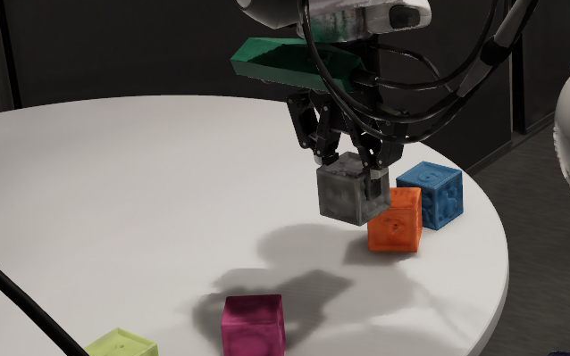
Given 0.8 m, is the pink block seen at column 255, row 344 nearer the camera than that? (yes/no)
No.
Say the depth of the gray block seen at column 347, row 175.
Roughly 1.38 m.
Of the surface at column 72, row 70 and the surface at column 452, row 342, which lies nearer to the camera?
I'd say the surface at column 452, row 342.
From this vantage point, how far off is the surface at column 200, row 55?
2.55 m, roughly.
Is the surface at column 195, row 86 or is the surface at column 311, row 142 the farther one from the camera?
It's the surface at column 195, row 86.
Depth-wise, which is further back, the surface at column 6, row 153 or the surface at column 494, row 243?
That's the surface at column 6, row 153.
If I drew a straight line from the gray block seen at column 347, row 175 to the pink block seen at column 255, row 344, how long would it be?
About 0.22 m.
